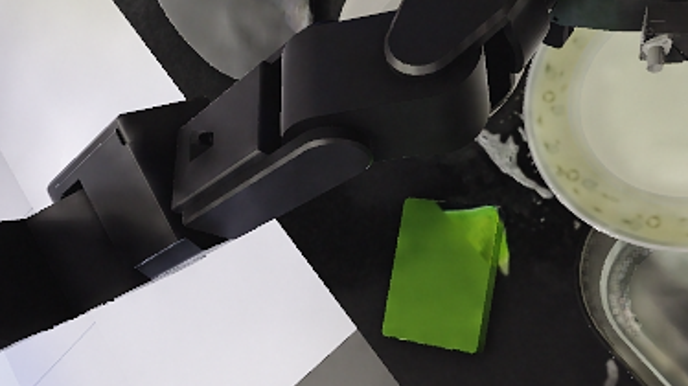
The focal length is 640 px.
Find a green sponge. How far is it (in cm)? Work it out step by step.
Location: (453, 311)
Endpoints: (432, 345), (455, 202)
Size in pixels = √((455 - 432)² + (345 - 202)²) = 145 px
True size ≈ 11.1 cm
Distance from the camera = focal length · true size / size in pixels = 640 · 11.1 / 145 = 49.0 cm
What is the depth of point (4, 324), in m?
0.416
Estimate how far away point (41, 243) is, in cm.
49.1
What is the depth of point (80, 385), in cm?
177.4
